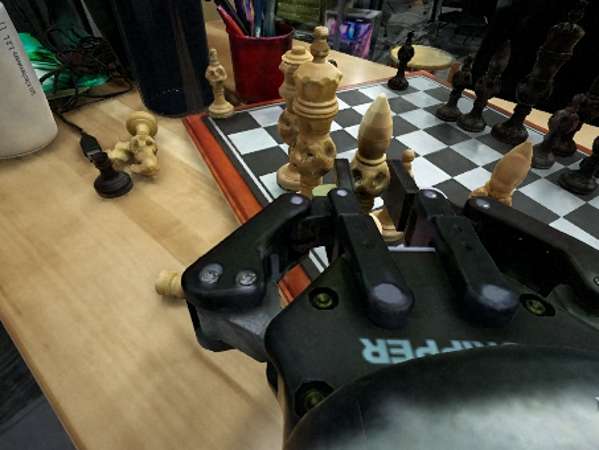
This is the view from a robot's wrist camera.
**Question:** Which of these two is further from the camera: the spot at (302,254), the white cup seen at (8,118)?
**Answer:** white cup seen at (8,118)

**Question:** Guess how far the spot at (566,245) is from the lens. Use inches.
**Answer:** 3.7

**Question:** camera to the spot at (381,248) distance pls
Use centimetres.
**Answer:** 8.7

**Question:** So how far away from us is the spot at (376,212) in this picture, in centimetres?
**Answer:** 22.6

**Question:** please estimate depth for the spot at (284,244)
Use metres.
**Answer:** 0.121

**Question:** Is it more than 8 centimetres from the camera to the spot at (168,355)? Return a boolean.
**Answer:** true

